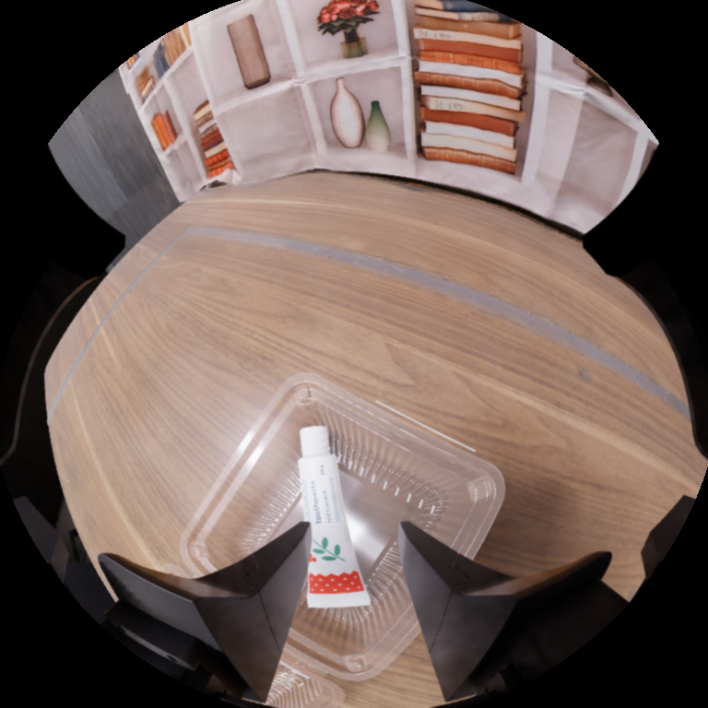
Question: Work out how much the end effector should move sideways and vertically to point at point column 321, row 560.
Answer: left 1.9 cm, then down 4.0 cm

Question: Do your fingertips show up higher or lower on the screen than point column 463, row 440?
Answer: lower

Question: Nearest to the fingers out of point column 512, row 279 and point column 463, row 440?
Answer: point column 463, row 440

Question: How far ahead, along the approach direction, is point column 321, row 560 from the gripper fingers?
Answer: 2.5 cm

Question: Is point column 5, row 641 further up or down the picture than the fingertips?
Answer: down

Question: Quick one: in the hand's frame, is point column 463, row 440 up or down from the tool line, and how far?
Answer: up 2.1 cm

